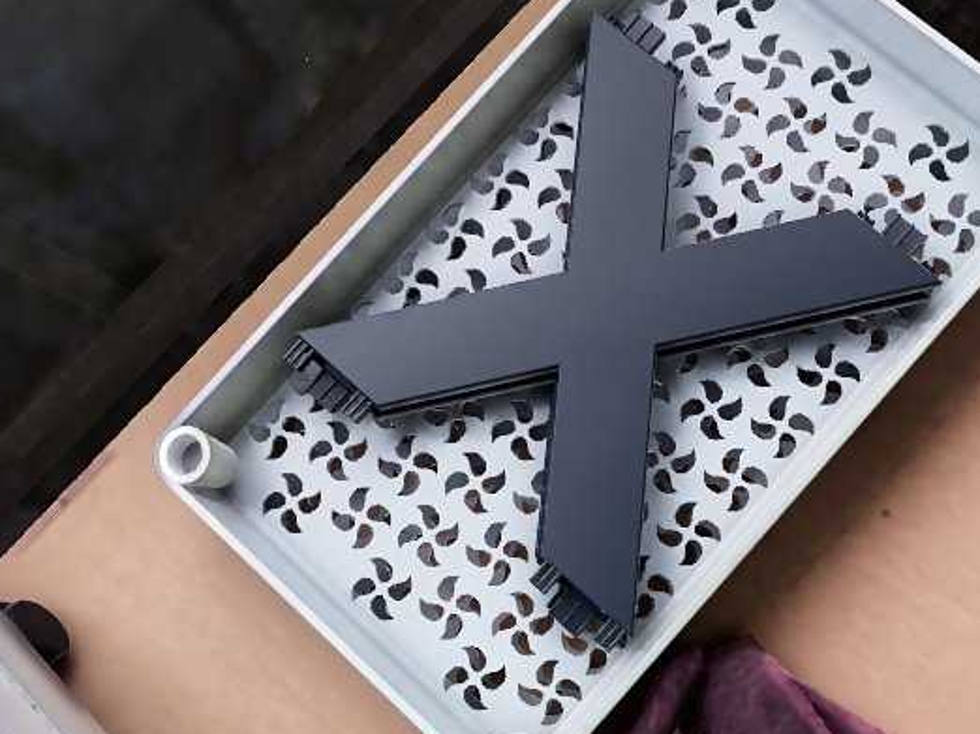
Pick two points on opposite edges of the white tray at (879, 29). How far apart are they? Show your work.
True span ≈ 17.6 cm
Edge pixels: (422, 151), (805, 486)
Span in the image = sqrt((805 - 422)^2 + (486 - 151)^2) = 509 px
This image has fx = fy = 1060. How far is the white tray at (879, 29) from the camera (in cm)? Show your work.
Distance = focal length * true span / span in the image = 1060 * 17.6 / 509 = 36.7 cm
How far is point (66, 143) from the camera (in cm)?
54.5
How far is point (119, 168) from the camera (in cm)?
58.9
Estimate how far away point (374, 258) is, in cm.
38.3
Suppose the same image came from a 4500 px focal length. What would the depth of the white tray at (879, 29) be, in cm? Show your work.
Distance = focal length * true span / span in the image = 4500 * 17.6 / 509 = 155.6 cm
